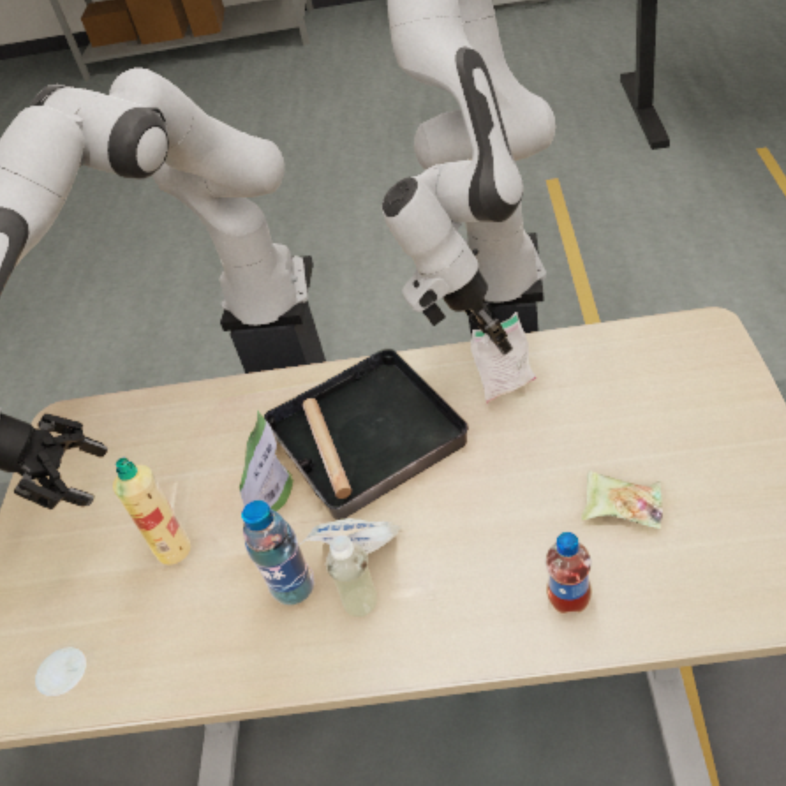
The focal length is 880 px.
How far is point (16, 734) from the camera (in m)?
1.25
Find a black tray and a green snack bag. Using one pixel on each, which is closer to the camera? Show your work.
Black tray: at (392, 420), depth ≈ 158.0 cm
Green snack bag: at (644, 508), depth ≈ 135.0 cm
Depths: 135.0 < 158.0
Closer: green snack bag
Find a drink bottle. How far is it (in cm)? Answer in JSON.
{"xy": [568, 589], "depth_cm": 120.7}
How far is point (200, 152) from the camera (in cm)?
148.0
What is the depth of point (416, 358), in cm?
169.4
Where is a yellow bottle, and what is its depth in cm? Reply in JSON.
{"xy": [154, 519], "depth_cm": 134.0}
